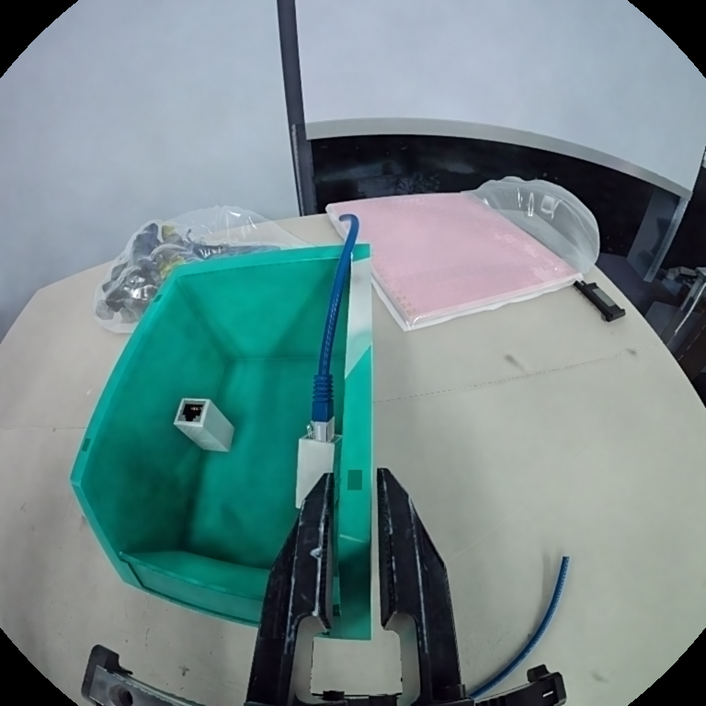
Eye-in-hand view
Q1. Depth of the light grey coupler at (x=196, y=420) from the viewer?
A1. ~143 millimeters

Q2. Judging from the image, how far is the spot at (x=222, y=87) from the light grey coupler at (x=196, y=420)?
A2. ~710 millimeters

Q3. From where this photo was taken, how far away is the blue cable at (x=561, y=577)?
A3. ~137 millimeters

